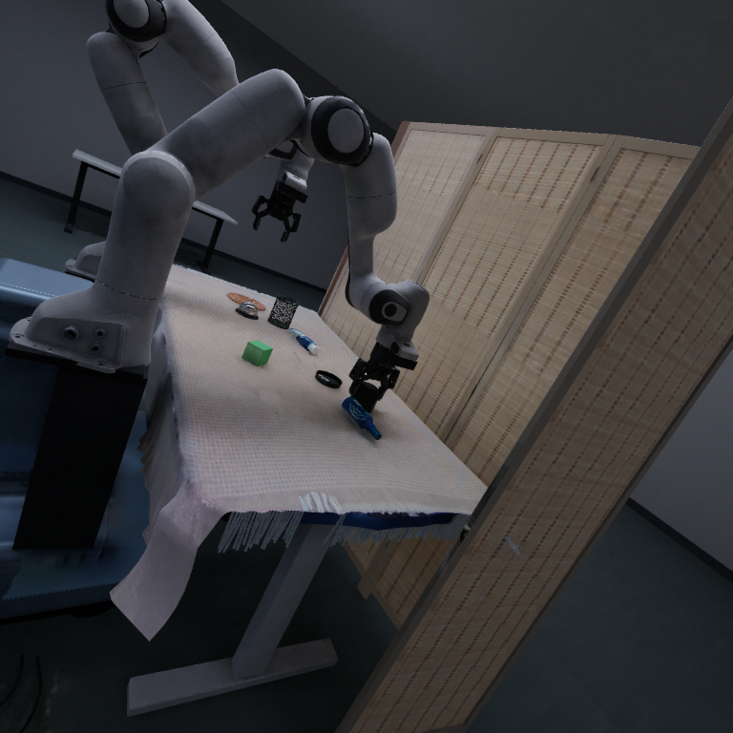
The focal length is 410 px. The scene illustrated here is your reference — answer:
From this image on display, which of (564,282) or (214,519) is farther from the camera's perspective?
(564,282)

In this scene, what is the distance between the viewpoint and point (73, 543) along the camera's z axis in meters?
0.880

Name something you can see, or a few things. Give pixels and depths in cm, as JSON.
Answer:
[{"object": "black mesh pen holder", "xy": [278, 323], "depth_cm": 150.0}, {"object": "green cube block", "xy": [252, 354], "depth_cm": 107.7}, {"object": "blue bottle", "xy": [363, 414], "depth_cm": 100.0}]

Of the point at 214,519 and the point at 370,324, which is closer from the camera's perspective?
the point at 214,519

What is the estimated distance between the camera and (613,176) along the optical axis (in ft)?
3.661

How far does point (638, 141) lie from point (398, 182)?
934 mm

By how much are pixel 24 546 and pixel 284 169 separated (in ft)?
3.696

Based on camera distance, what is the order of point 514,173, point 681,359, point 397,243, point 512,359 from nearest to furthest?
point 681,359 < point 512,359 < point 514,173 < point 397,243

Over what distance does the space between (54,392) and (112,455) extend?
170 millimetres

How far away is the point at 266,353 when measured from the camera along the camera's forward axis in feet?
3.581

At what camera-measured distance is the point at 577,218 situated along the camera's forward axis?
45.74 inches

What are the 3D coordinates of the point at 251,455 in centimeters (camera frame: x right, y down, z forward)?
(-20.0, 15.5, 71.0)

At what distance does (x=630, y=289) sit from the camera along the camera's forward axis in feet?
2.159

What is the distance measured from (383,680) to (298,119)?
45.25 inches

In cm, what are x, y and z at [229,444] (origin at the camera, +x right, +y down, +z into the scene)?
(-23.9, 13.6, 71.2)

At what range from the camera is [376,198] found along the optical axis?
0.837 m

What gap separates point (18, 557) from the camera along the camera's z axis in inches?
33.07

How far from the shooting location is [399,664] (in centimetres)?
90.5
